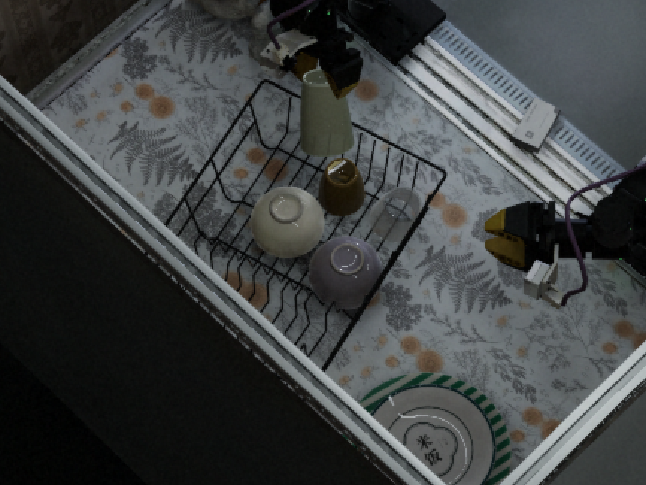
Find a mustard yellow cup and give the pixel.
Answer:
(349,197)

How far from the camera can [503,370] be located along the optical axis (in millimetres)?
3505

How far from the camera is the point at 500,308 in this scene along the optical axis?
355.0 centimetres

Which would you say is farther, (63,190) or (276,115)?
(276,115)

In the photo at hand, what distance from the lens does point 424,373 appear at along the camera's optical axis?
11.411 ft

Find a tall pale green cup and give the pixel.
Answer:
(325, 138)

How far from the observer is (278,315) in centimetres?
351.8

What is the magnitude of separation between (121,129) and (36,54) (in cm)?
18.6

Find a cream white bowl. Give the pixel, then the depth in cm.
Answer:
(299,227), 352.5 cm

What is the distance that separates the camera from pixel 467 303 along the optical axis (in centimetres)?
355.4

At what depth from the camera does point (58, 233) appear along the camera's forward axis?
2.78m

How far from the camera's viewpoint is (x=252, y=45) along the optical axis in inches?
146.11

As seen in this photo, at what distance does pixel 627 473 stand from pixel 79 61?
142.1cm

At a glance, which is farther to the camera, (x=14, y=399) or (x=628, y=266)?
(x=14, y=399)

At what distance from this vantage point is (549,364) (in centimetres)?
350.8

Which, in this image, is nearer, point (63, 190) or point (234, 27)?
point (63, 190)

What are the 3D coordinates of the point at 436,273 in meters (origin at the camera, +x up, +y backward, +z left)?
(-0.049, -3.576, -0.176)

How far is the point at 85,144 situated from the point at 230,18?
31.7cm

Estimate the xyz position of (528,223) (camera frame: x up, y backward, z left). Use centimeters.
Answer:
(2.7, -325.5, -29.1)

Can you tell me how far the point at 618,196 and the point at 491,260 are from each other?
16.48 inches
